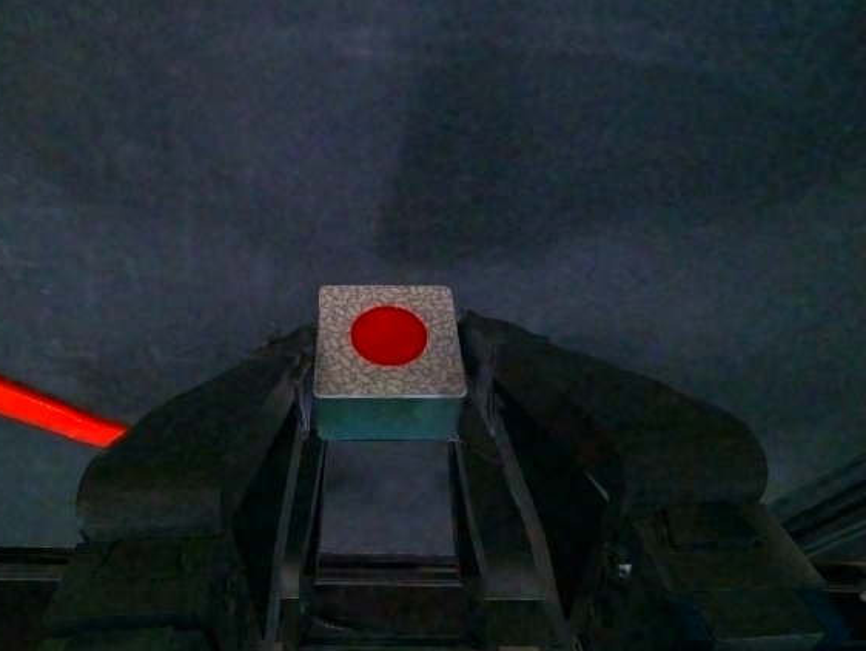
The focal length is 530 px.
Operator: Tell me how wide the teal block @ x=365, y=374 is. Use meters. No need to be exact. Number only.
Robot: 0.04
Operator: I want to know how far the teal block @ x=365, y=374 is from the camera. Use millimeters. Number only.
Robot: 129
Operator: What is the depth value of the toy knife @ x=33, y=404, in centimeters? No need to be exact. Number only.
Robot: 24
